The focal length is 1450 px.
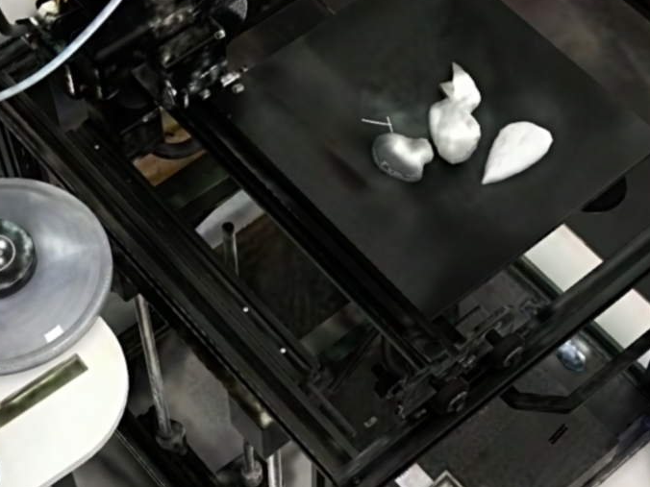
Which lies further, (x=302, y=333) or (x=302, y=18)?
(x=302, y=18)

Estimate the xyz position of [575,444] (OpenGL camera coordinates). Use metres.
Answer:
(0.219, -0.176, -1.268)

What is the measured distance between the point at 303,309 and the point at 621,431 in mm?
314

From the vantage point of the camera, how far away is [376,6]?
1067 mm

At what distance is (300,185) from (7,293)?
0.806 feet

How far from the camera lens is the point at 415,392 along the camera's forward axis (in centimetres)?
83.7

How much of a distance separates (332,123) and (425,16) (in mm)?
119

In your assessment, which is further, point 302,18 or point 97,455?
point 302,18

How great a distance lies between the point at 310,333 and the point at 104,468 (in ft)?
1.439

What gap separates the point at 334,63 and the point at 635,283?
10.91 inches

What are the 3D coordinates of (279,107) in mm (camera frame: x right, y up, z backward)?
(-32, 96, -1018)

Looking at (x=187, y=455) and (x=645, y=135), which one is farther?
(x=187, y=455)

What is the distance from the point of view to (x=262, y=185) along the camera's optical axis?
2.906 ft

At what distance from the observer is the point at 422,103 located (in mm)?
1021

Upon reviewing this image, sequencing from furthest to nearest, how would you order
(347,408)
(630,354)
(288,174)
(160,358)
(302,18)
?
(302,18), (160,358), (347,408), (288,174), (630,354)

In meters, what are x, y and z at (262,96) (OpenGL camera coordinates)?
(-0.044, 0.104, -1.022)

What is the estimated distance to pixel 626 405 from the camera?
1341 mm

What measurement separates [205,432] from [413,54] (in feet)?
1.560

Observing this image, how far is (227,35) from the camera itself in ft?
3.181

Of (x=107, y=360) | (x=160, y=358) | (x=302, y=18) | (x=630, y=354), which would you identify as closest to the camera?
(x=107, y=360)

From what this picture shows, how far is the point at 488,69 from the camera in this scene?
1.038 meters

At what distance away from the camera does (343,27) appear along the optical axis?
1.056 m

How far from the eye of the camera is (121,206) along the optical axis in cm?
91.2
